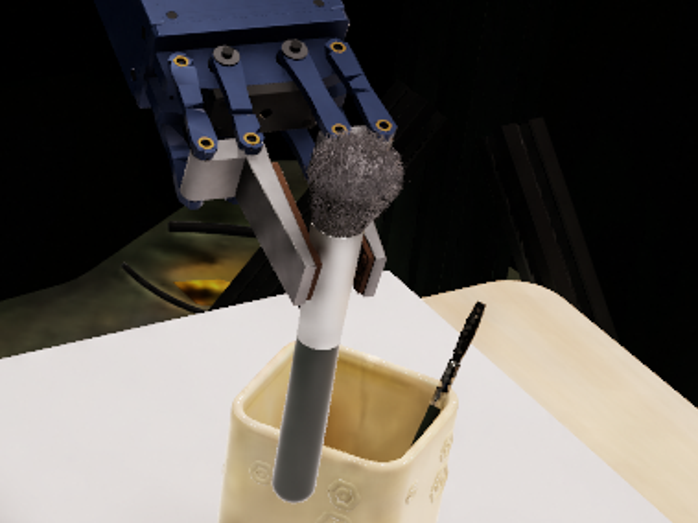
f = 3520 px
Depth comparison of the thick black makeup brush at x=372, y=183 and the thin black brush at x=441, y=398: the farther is the thin black brush.
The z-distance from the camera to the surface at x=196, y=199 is 4 ft.
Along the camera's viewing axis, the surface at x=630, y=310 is 10 ft out.
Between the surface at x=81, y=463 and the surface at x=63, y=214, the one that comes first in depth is the surface at x=81, y=463.
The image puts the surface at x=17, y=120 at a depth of 10 ft.
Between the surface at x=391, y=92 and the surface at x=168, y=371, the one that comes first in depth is the surface at x=168, y=371.
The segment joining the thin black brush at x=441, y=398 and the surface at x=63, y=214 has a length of 5 ft.
